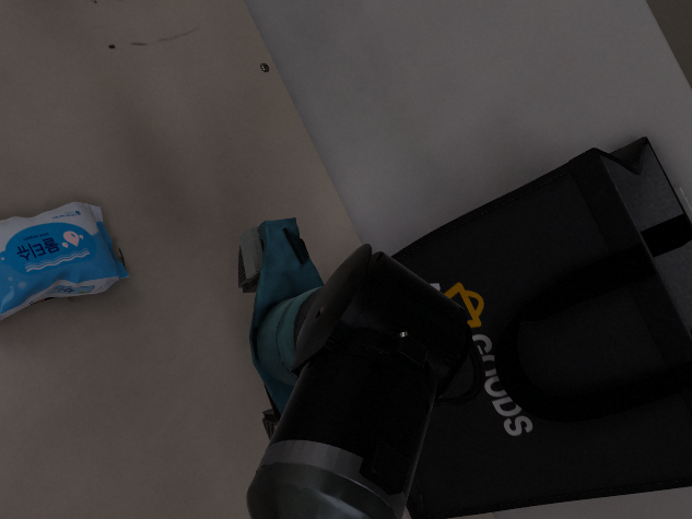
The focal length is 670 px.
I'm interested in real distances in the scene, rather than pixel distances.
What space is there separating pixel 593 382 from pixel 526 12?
14.33 inches

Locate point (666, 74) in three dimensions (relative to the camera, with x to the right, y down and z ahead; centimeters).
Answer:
(28.4, -16.4, 58.6)

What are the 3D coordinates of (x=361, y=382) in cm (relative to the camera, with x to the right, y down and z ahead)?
(0.6, 4.6, 25.1)

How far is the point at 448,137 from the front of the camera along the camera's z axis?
760mm

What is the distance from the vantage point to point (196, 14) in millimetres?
866

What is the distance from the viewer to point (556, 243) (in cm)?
57.0

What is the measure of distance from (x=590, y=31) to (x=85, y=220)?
1.641ft

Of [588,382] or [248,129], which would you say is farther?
[248,129]

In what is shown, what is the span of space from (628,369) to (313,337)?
14.86 inches

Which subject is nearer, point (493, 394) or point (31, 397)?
point (31, 397)

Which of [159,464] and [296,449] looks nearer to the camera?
[296,449]

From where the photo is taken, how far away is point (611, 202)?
1.724 feet

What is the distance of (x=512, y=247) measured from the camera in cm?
60.1

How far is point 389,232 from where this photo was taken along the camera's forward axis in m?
0.860

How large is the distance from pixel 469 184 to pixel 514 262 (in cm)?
17.8

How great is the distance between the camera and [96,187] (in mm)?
697

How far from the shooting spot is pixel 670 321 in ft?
1.693
